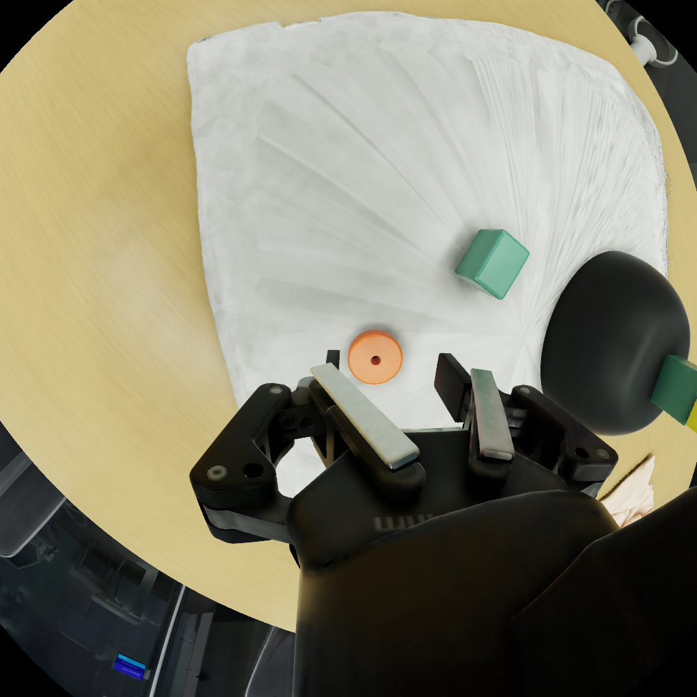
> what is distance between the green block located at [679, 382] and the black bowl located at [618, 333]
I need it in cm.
They're about 6.5 centimeters apart.
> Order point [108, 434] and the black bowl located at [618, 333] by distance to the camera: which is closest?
The black bowl located at [618, 333] is nearer the lens.
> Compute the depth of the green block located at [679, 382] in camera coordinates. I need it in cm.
Around 12.0 centimeters.
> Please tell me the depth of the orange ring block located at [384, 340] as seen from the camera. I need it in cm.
Looks like 19.1 centimeters.
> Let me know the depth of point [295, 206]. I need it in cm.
Roughly 17.1 centimeters.
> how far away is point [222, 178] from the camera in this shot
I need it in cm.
Roughly 16.1 centimeters from the viewpoint.
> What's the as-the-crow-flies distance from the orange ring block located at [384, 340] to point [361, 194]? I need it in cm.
It comes to 9.2 centimeters.
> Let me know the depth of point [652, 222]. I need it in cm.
The depth is 16.9 centimeters.
